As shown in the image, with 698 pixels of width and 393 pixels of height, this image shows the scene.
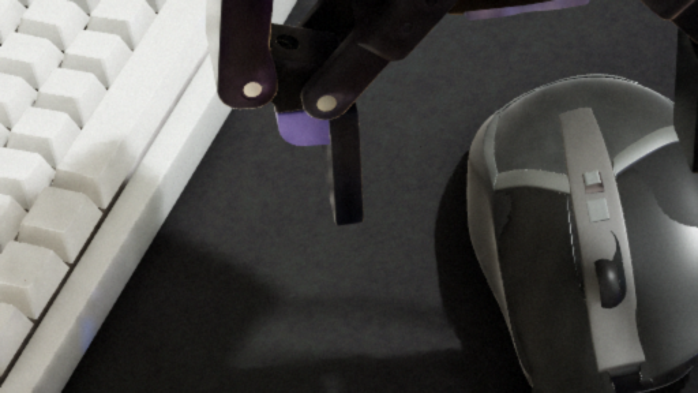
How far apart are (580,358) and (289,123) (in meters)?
0.127

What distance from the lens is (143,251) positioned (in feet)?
2.520

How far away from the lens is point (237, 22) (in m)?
0.599

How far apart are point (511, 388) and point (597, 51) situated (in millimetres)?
149

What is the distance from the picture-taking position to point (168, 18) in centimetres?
80.7

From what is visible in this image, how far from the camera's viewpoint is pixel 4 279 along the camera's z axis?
725 mm

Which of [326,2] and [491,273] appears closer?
[326,2]

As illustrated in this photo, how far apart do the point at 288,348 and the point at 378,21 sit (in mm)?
161

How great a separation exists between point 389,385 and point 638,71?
0.154 m

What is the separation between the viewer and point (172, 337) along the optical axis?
74.4cm

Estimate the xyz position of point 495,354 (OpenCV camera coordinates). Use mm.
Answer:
(41, 45, 732)

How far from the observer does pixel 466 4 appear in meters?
0.611

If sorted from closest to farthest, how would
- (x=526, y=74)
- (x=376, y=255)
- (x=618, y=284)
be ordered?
(x=618, y=284), (x=376, y=255), (x=526, y=74)

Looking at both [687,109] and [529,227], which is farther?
[529,227]

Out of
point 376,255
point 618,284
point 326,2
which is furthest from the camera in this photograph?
point 376,255

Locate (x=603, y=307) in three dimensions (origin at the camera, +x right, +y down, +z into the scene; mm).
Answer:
(70, 31, 710)

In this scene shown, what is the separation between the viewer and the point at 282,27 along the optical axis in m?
0.627

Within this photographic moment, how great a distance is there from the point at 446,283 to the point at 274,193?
0.066 meters

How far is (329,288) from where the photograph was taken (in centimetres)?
75.5

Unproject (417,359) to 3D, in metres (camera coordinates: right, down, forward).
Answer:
(0.019, 0.046, 0.732)

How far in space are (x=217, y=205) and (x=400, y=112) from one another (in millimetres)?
68

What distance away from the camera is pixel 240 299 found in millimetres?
754

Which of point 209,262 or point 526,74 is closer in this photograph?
point 209,262
